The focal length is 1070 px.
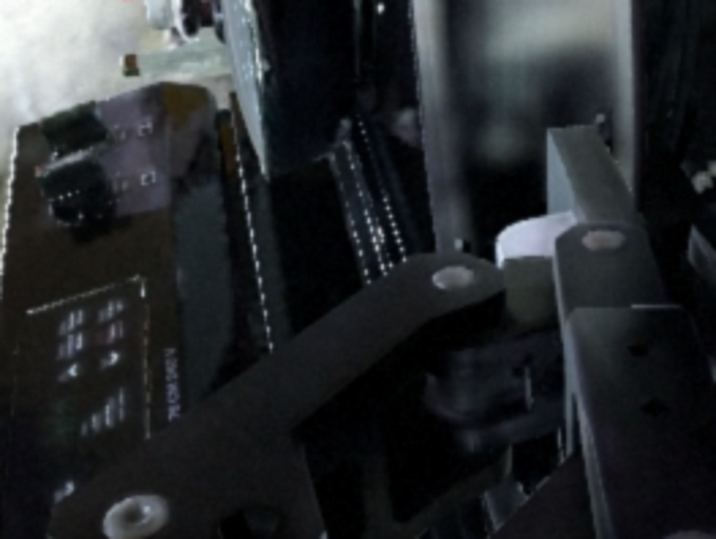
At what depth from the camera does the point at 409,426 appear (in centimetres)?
13.4

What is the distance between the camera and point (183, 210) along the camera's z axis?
32.69 inches

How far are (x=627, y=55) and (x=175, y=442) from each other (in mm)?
83

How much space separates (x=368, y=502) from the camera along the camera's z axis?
113 mm

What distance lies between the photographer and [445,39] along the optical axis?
1.160 feet

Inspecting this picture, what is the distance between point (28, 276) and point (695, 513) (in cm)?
78.5

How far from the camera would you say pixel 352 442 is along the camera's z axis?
10.7 cm

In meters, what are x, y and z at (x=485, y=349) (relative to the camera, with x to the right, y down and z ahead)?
(0.014, 0.009, 0.120)

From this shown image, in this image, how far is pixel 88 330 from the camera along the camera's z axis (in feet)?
2.468

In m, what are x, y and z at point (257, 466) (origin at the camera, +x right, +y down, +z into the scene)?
(-0.009, 0.017, 0.095)

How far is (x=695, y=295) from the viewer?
13.0cm

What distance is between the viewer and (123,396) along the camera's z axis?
2.291 feet
